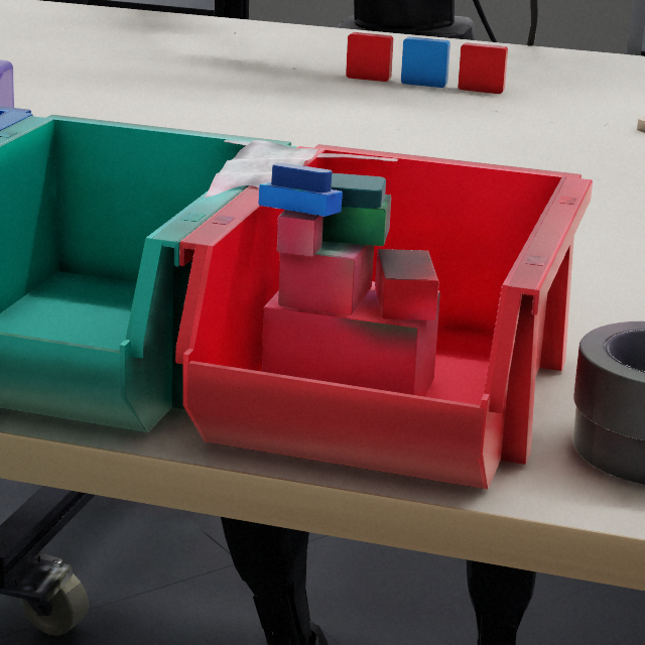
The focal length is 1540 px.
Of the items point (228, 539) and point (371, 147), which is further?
point (228, 539)

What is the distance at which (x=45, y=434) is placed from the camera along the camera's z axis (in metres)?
0.55

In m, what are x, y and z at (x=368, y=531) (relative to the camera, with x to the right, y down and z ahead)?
(0.016, 0.071, 0.520)

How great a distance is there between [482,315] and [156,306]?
165 millimetres

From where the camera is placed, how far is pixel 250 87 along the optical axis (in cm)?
107.2

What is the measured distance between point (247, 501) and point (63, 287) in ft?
0.63

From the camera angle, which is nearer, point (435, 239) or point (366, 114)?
point (435, 239)

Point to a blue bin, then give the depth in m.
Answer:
(11, 116), 0.675 m

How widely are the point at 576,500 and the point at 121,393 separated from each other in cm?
15.9

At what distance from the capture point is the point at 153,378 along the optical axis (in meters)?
0.55

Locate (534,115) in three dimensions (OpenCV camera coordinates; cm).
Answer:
(14.2, -13.8, 102.8)

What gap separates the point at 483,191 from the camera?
0.63 metres

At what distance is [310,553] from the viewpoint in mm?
2003

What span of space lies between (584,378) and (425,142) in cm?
43.4

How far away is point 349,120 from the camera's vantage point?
0.99 metres

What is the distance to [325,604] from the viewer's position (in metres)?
1.89

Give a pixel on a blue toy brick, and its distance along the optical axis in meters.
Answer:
(303, 188), 0.547 meters

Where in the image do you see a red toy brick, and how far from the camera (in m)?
(414, 292), 0.551 m

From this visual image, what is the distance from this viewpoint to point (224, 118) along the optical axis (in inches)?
38.85

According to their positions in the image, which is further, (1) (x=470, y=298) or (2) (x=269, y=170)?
(1) (x=470, y=298)
